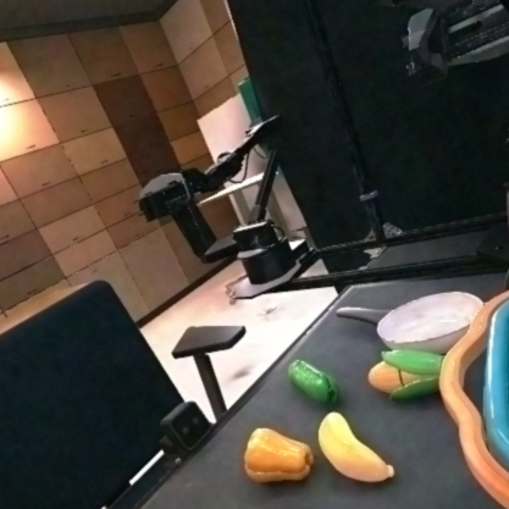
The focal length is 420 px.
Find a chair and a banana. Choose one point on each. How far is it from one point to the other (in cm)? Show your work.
Chair: pixel (75, 404), depth ~ 94.1 cm
Banana: pixel (343, 452), depth ~ 35.4 cm
Gap across the image ~ 44.1 cm
Depth gap = 94.1 - 35.4 = 58.7 cm
Total distance = sqrt(gap across the image**2 + depth gap**2) = sqrt(44.1**2 + 58.7**2) = 73.4 cm
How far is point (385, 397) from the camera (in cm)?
44.5
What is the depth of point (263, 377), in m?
0.597
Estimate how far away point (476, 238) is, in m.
0.710
